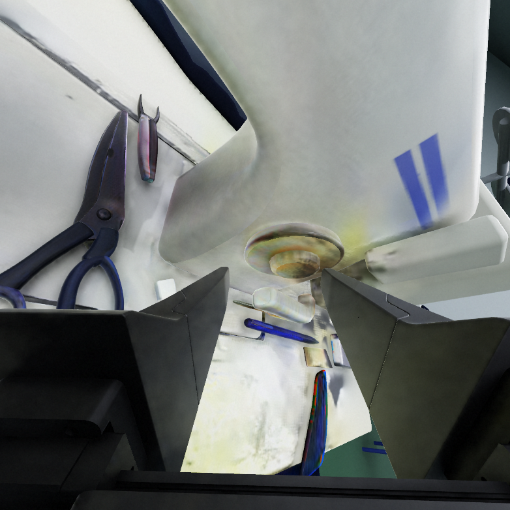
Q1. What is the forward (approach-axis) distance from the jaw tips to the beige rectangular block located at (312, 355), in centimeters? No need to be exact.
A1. 13

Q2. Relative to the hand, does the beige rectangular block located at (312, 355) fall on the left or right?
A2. right

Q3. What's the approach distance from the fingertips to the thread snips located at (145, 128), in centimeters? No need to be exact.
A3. 13

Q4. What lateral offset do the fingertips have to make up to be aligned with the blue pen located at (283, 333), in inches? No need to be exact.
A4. right: 1

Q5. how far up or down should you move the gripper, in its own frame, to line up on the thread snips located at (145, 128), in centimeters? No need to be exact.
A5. up: 9

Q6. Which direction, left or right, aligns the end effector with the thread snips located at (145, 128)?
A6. left

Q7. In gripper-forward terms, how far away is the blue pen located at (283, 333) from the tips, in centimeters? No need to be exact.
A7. 11

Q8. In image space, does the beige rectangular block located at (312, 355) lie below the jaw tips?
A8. yes

